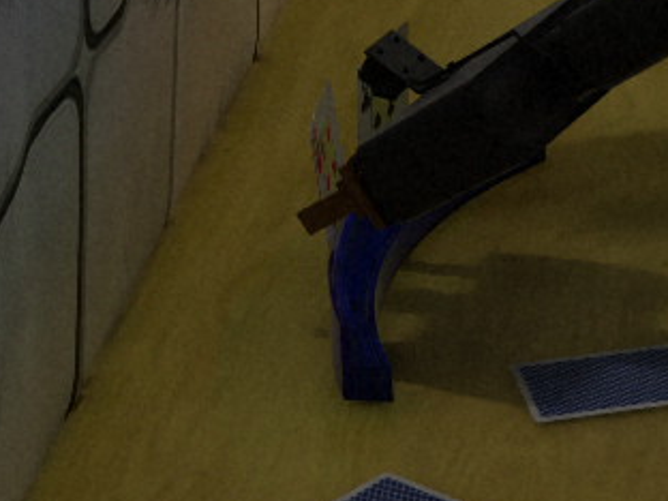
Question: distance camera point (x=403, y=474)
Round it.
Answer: 2.4m

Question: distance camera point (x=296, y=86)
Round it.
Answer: 2.8m

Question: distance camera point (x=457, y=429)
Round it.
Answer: 2.5m

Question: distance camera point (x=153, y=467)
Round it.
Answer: 2.5m

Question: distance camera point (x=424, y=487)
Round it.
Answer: 2.4m

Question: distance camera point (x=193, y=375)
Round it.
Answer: 2.5m

